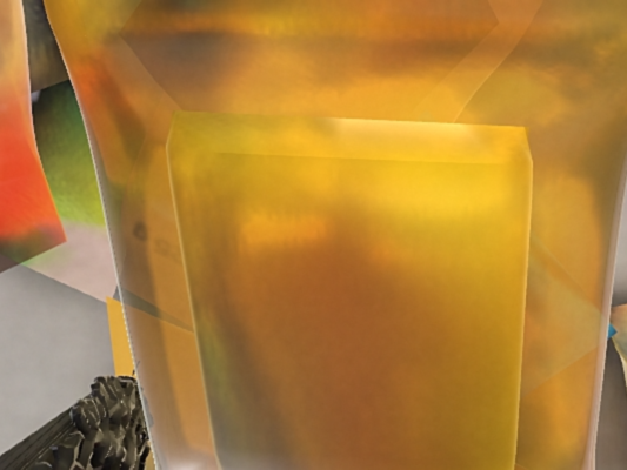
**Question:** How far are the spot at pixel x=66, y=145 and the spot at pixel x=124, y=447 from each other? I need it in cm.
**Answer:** Best guess: 5.9 centimetres.

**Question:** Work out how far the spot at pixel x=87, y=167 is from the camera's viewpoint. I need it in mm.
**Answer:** Its depth is about 112 millimetres.

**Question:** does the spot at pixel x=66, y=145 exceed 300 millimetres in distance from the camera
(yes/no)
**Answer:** No.

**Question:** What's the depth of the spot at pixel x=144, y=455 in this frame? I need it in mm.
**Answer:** Maybe 97 millimetres.

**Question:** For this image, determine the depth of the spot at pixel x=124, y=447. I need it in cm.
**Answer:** I'd say 9.0 centimetres.

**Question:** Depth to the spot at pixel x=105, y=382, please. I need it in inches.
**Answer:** Approximately 3.3 inches.

